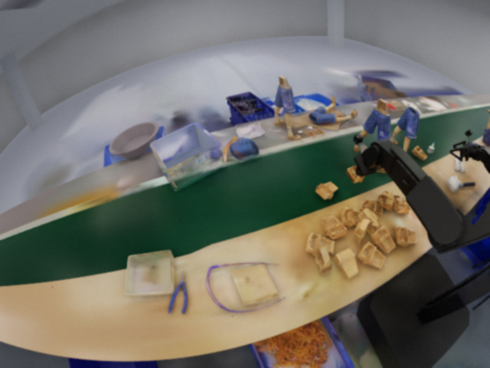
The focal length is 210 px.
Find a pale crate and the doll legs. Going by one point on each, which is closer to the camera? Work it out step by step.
Pale crate: at (187, 165), depth ≈ 84.7 cm
Doll legs: at (412, 124), depth ≈ 74.6 cm
Comparison: 74.6 < 84.7
Closer: doll legs
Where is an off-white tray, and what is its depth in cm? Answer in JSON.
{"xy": [139, 272], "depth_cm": 62.9}
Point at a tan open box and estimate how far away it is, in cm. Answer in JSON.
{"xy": [403, 240], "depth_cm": 55.2}
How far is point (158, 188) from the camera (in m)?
0.94
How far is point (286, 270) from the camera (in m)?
0.60
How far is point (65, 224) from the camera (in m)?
0.83
